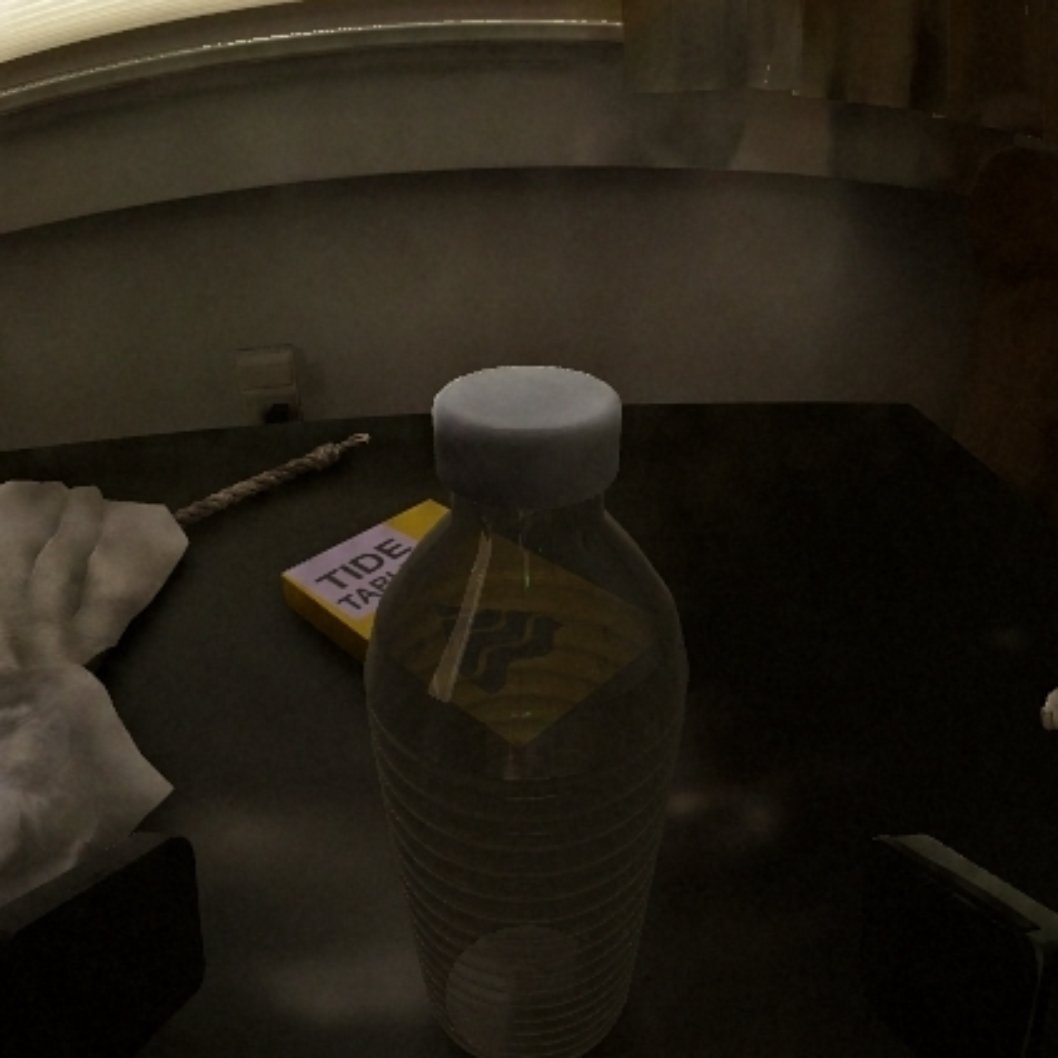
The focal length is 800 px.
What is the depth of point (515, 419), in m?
0.12
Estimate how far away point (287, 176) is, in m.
0.80
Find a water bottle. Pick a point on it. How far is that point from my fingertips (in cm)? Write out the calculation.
Where the fingertips would meet: at (528, 899), depth ~ 10.0 cm
Water bottle: at (582, 640), depth ~ 12.5 cm
Forward = object depth - fingertip depth = 12.5 - 10.0 = 2.5 cm
Right of the fingertips ~ 0.8 cm
Down from the fingertips ~ -3.3 cm
Total distance = sqrt(forward**2 + right**2 + down**2) = sqrt(2.5**2 + 0.8**2 + (-3.3)**2) = 4.2 cm
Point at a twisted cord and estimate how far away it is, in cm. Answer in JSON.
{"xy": [319, 462], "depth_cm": 53.6}
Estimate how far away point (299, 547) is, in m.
0.46
